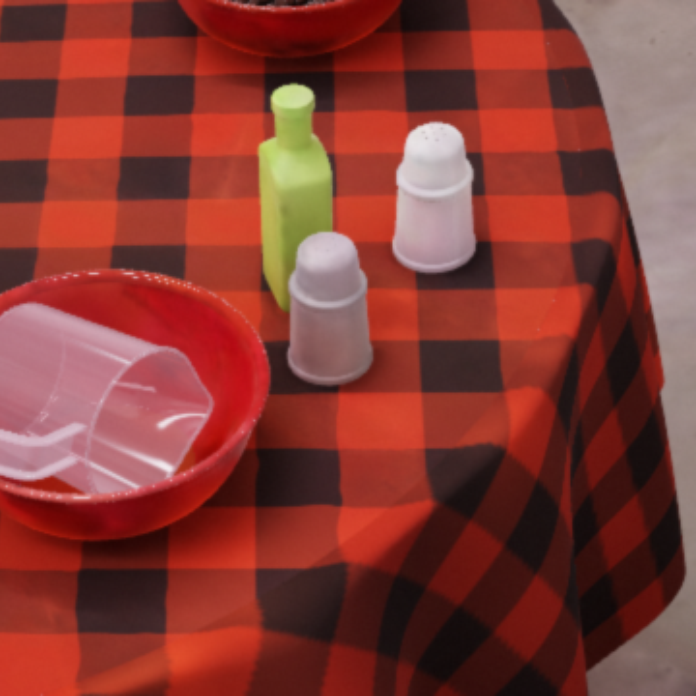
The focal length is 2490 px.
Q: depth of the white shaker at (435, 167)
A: 1.25 m
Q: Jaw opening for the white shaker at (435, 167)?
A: 0.04 m
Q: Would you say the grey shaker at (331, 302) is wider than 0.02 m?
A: Yep
